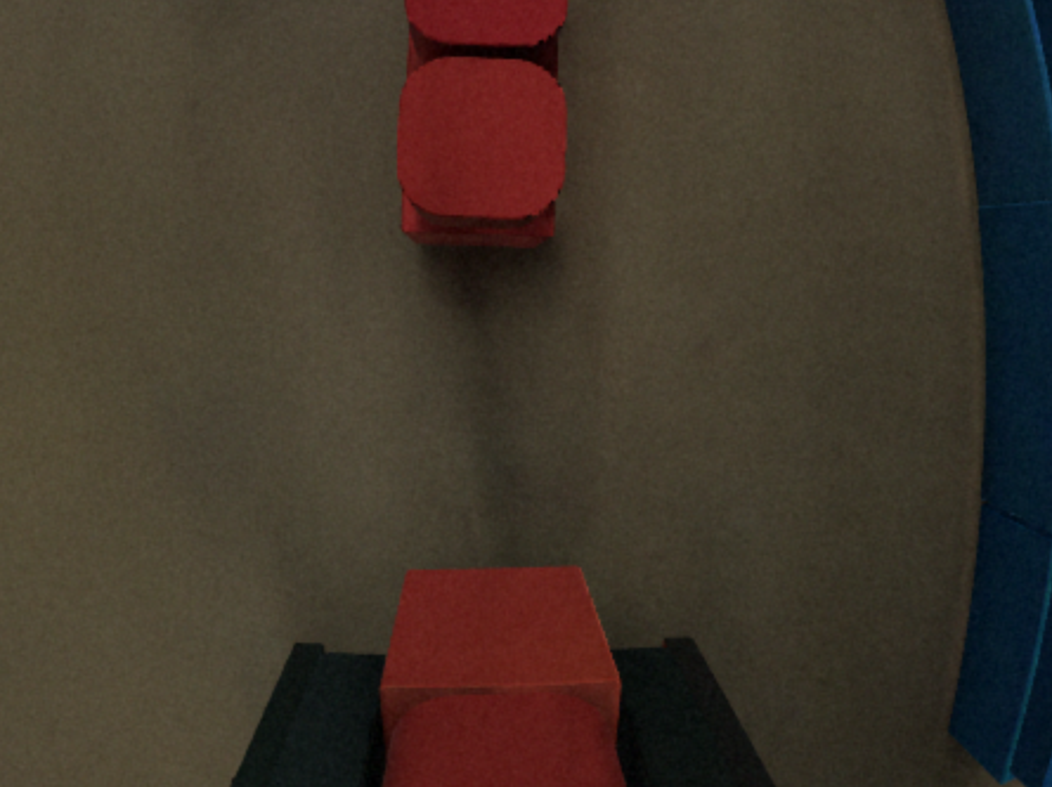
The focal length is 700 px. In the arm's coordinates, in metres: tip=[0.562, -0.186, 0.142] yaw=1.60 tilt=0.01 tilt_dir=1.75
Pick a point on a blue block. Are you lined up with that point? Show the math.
Blue block: at (1031, 140)
Spot straight below the gripper: (484, 533)
Gap right in the image ≈ 0.152 m
Gap up in the image ≈ 0.117 m
Image right, in the arm's axes = (cos(yaw), sin(yaw)) = (cos(1.60), sin(1.60)) = (-0.029, 1.000)
Image up, in the arm's axes = (-sin(yaw), cos(yaw)) = (-1.000, -0.029)
Move = gap right * image right + gap up * image up = 0.152 * (-0.029, 1.000) + 0.117 * (-1.000, -0.029) = (-0.121, 0.149) m
Target = tip + move = (0.562, -0.186) + (-0.121, 0.149) = (0.441, -0.037) m
Distance to move = sqrt((-0.121)^2 + 0.149^2) = 0.192 m
Lined up (within 0.02 m)? 0.192 >= 0.02, so no
